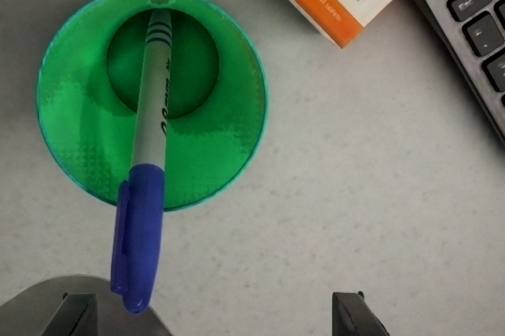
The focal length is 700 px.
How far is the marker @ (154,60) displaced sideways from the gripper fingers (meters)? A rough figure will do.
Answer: left 0.02 m
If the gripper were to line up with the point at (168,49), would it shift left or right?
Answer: left
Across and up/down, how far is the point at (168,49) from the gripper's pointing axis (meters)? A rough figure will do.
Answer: left 0.02 m, up 0.07 m
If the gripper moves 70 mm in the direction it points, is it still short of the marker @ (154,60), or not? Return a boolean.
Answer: true
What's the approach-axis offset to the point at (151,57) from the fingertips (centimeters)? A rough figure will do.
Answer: about 12 cm
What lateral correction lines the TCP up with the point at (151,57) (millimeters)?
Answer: left 23 mm
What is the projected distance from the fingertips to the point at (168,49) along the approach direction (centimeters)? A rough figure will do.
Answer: about 12 cm
